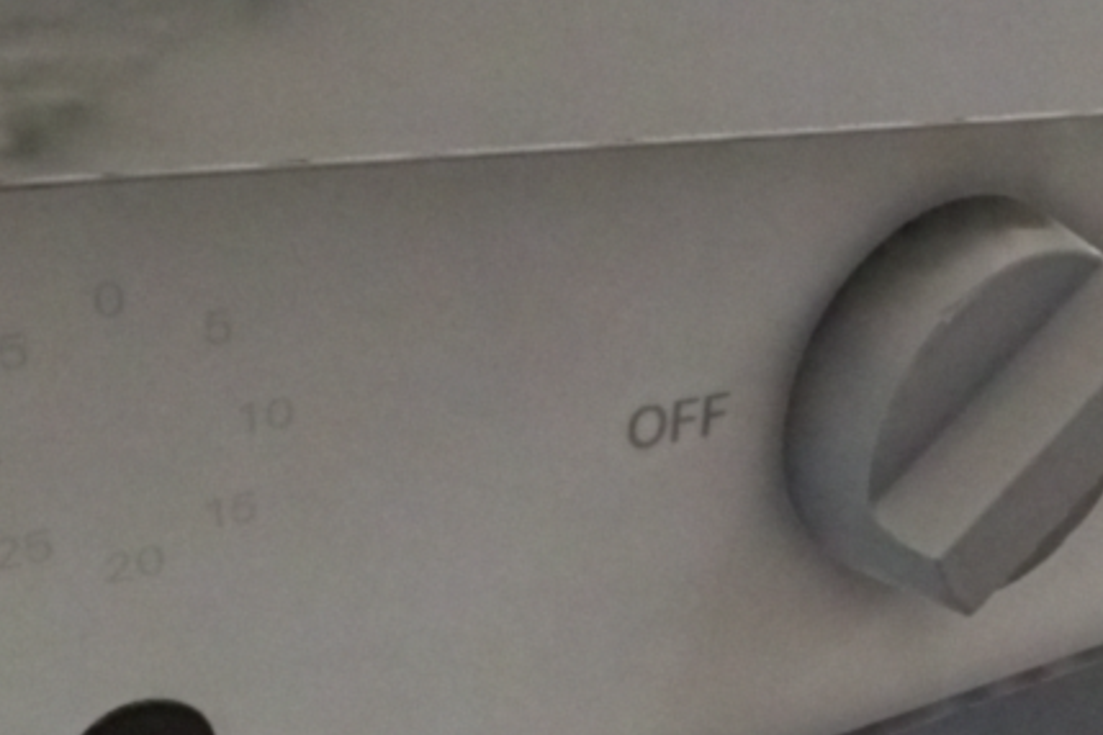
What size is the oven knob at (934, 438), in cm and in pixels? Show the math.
Actual size ≈ 4.3 cm
Edges: (841, 562), (1085, 241)
Apparent size = √((1085 - 841)² + (562 - 241)²) = 403 px
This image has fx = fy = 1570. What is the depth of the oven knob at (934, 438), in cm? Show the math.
Distance from the camera = focal length × actual size / apparent size = 1570 × 4.3 / 403 = 16.8 cm
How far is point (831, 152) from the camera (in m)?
0.155
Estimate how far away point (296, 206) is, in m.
0.125
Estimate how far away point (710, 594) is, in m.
0.174
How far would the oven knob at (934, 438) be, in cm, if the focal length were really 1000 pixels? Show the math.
Distance from the camera = focal length × actual size / apparent size = 1000 × 4.3 / 403 = 10.7 cm
